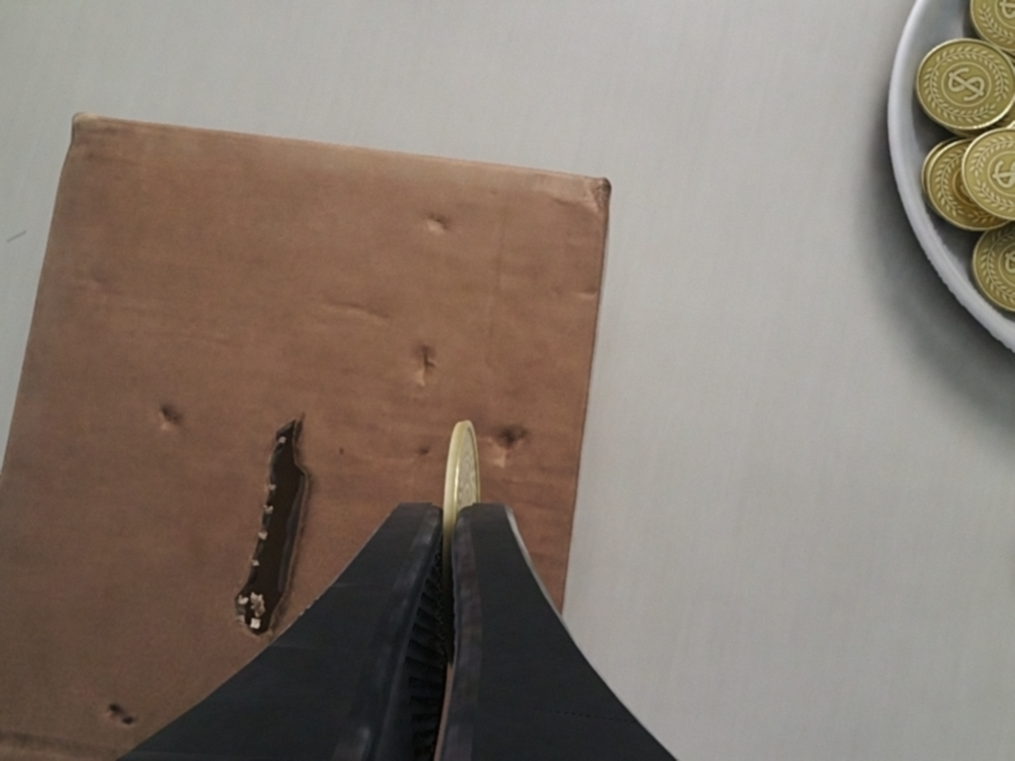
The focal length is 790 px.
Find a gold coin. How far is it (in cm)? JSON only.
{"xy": [980, 77], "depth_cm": 28.0}
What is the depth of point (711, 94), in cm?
29.5
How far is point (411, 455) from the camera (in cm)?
17.9
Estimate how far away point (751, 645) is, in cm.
27.1
